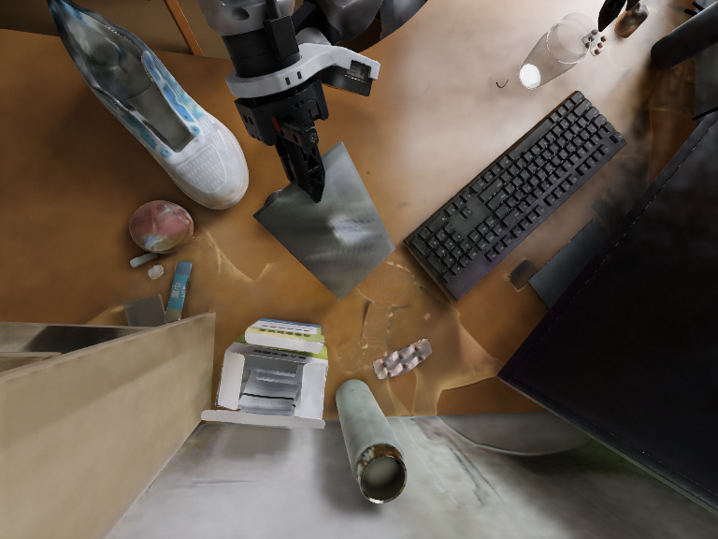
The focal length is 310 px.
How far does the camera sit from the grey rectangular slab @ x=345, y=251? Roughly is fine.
37cm
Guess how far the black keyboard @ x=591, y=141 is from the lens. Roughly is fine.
54cm
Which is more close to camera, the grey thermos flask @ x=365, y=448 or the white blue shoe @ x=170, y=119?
the grey thermos flask
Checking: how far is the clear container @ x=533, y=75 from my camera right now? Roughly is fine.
52cm
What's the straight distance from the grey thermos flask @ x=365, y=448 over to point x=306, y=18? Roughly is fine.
68cm
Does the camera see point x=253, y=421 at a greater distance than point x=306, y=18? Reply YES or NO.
NO
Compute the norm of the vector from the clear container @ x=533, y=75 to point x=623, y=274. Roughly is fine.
36cm
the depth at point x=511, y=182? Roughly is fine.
52cm
